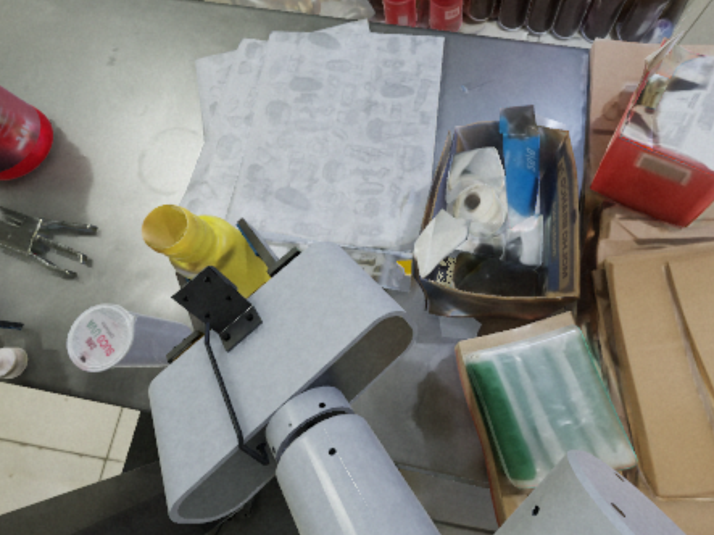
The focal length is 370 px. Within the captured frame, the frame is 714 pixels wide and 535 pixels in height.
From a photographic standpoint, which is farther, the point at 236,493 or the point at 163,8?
the point at 163,8

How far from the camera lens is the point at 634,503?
103 millimetres

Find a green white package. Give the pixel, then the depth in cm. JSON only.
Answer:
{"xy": [526, 413], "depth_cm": 31.3}

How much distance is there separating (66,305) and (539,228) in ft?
2.221

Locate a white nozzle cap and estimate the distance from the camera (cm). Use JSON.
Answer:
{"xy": [7, 361], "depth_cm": 59.2}

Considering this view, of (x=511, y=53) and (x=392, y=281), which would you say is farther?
(x=511, y=53)

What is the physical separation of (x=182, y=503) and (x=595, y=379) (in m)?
0.331

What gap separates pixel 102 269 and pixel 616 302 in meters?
0.698

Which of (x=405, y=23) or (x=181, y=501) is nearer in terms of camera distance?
(x=181, y=501)

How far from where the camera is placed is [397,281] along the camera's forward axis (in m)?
0.512

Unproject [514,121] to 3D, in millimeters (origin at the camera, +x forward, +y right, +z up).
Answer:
(414, 190, 171)

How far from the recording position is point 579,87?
53.9cm

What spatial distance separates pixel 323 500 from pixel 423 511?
0.146 ft

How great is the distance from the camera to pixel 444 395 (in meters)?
0.464

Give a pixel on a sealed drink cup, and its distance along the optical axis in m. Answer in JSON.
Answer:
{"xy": [102, 337], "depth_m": 0.457}

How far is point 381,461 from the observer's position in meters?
0.170

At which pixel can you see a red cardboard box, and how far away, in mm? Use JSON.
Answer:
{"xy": [709, 124], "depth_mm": 352}

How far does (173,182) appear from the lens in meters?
0.639

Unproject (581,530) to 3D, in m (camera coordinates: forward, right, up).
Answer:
(0.090, 0.063, -0.074)

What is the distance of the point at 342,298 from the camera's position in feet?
0.717

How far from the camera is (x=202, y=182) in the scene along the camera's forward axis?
0.624m
